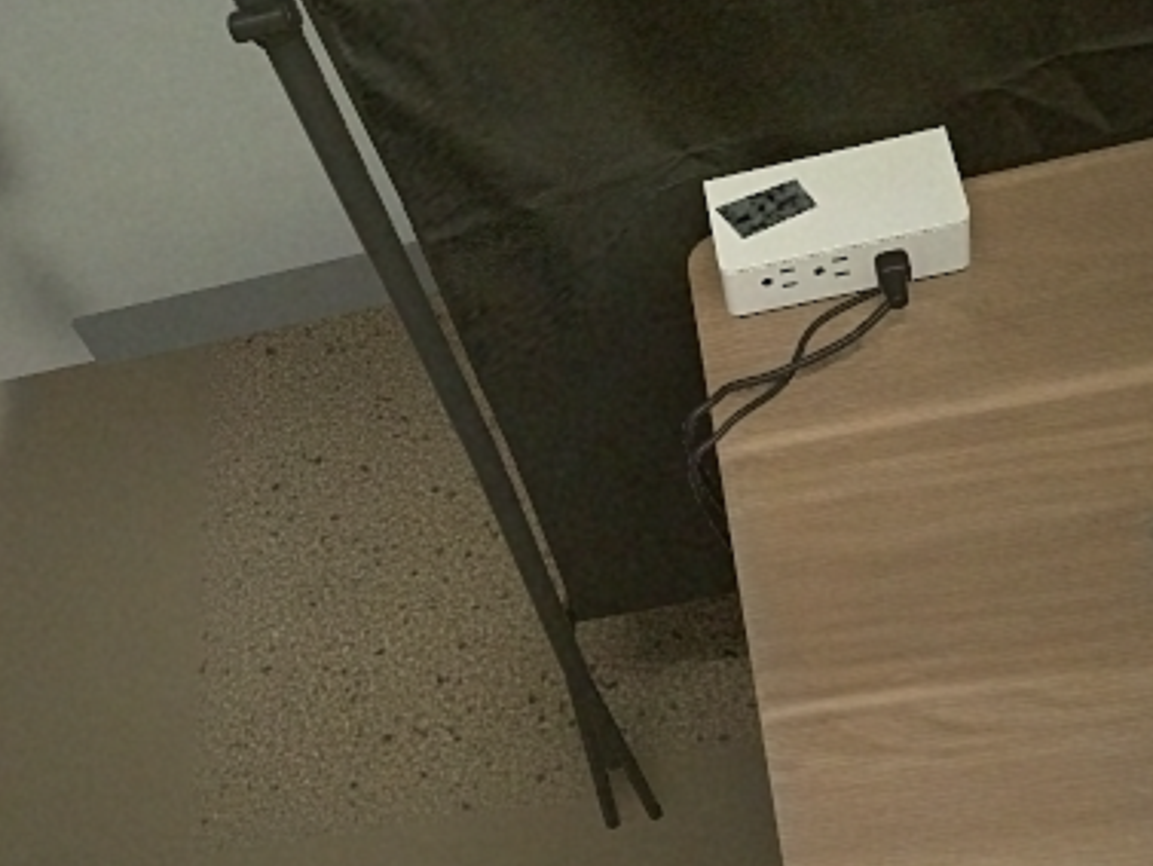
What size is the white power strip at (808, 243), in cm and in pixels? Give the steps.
Physical size ≈ 14.0 cm
Opposite edges: (719, 264), (968, 206)
Size in pixels = √((968 − 719)² + (264 − 206)²) = 256 px
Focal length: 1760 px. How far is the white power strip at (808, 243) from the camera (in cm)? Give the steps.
Depth = focal length × physical size / size in pixels = 1760 × 14.0 / 256 = 96.2 cm
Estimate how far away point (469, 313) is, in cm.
114.9
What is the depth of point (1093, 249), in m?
1.00
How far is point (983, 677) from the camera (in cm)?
88.7
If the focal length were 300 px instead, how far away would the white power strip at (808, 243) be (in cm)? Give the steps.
Depth = focal length × physical size / size in pixels = 300 × 14.0 / 256 = 16.4 cm
